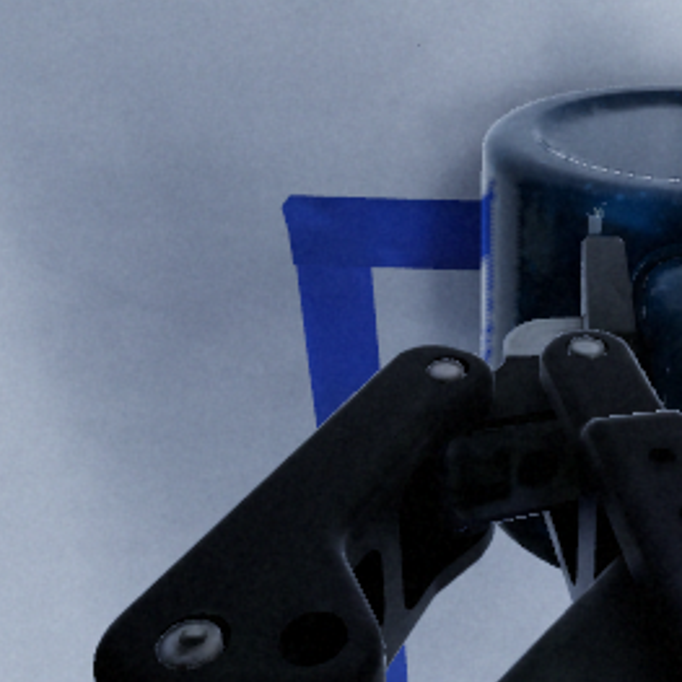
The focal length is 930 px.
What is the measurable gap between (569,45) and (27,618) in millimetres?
305

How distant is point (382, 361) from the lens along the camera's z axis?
311 mm

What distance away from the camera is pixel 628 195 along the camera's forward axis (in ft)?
0.56

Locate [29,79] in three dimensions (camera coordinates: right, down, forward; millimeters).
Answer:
(-89, -78, 286)

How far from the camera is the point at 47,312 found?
32.9 centimetres

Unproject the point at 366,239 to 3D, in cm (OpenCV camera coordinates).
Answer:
(0.9, -3.2, 28.9)

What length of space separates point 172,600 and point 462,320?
215 mm

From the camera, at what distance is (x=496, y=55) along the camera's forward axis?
24.9 cm

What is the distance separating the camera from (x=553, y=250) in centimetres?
18.4

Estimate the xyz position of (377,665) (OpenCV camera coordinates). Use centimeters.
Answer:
(0.4, 2.6, 8.2)

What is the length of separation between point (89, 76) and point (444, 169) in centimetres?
10.6

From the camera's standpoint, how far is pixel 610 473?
3.64 inches

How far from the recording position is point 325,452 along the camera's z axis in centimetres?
10.6

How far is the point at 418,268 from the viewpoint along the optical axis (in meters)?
0.29

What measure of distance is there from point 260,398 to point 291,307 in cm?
3.8

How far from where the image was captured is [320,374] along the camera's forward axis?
0.32m
